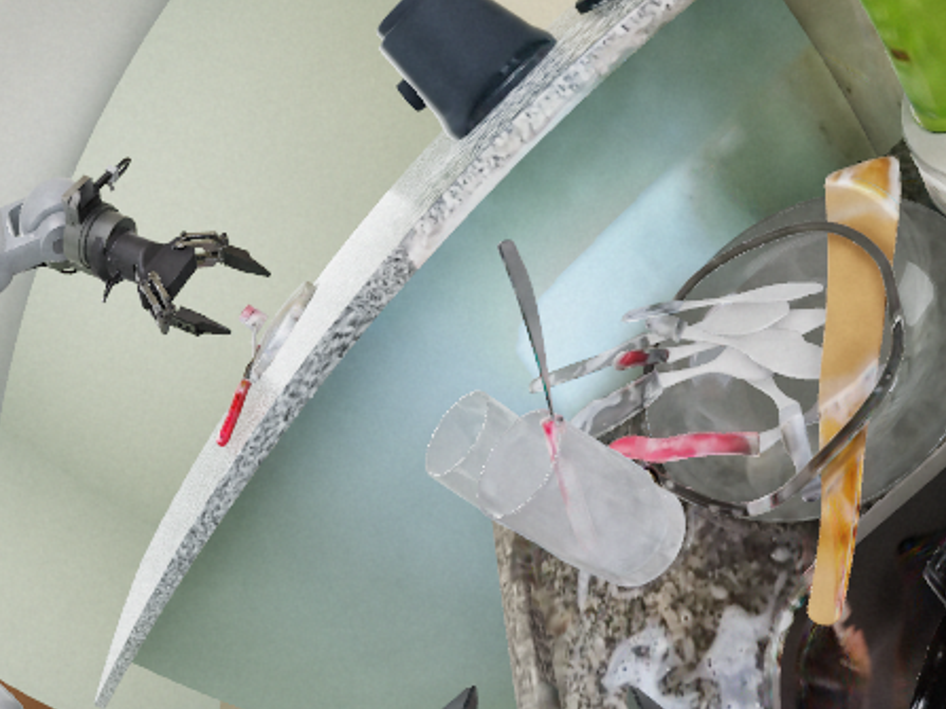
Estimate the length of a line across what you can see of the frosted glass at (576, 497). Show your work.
Real size ≈ 12.7 cm
Edge pixels: (492, 448), (676, 555)
Size in pixels = √((676 - 492)² + (555 - 448)²) = 213 px
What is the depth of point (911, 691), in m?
0.280
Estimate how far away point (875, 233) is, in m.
0.284
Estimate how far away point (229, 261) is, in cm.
52.0
